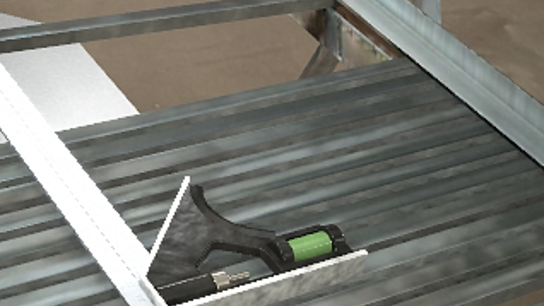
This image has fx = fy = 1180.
How far off is the combination square at pixel (305,257) from the spot at (300,274) in centimeters?
Answer: About 2.1 centimetres
How far off is the spot at (414,178) from the spot at (19,294) in centimeters?
Answer: About 23.8 centimetres
How far off is the spot at (534,70) from the spot at (342,236) in centimeters?
Answer: About 210.9 centimetres
How far off is the spot at (65,204) from the spot at (508,94) in centimeters?
Answer: About 29.1 centimetres
Which has the larger distance to the camera, the spot at (414,178) or the combination square at pixel (305,257)?
Answer: The spot at (414,178)
Does the spot at (300,274) lie farther from the camera than the spot at (534,70)?
Answer: No
Range to the spot at (508,94) in centimeters?
Answer: About 72.2 centimetres
The spot at (342,236) — depth in centimeters?
Answer: About 57.7 centimetres
